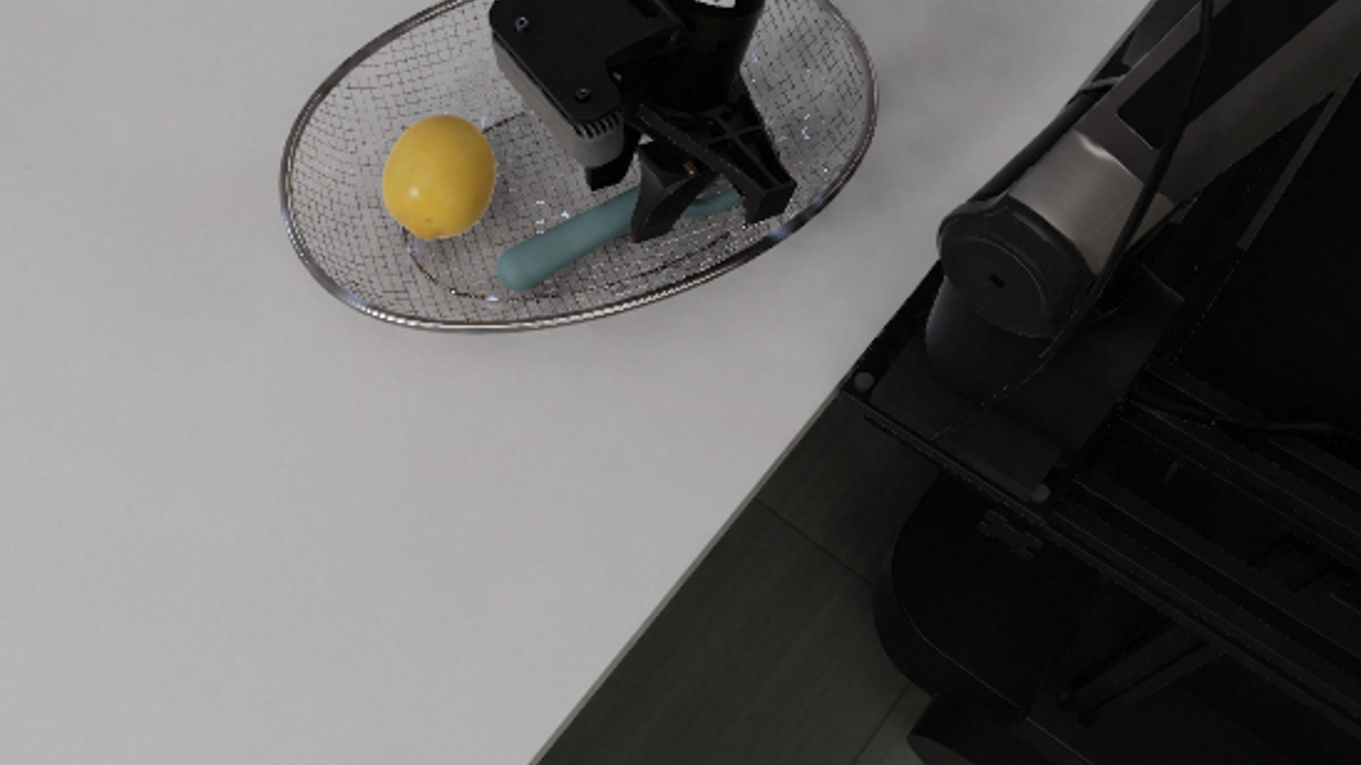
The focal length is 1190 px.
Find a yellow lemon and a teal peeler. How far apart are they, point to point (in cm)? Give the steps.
Yellow lemon: at (425, 160), depth ≈ 60.0 cm
Teal peeler: at (597, 222), depth ≈ 61.7 cm
Difference across the image ≈ 9.1 cm
Depth difference = 61.7 - 60.0 = 1.7 cm
Distance = sqrt(difference across the image^2 + depth difference^2) = sqrt(9.1^2 + 1.7^2) = 9.3 cm
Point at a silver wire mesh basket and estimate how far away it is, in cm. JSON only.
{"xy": [413, 324], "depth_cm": 55.8}
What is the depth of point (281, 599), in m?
0.570
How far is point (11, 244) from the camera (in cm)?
67.7
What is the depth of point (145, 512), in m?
0.595
